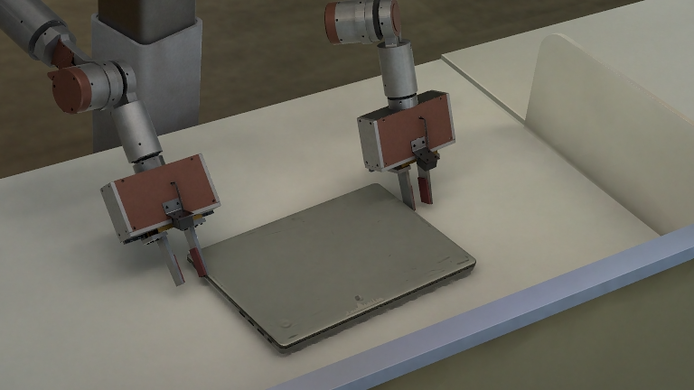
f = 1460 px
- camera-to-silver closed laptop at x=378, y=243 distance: 2.22m.
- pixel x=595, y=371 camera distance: 1.90m.
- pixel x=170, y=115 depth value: 2.54m.
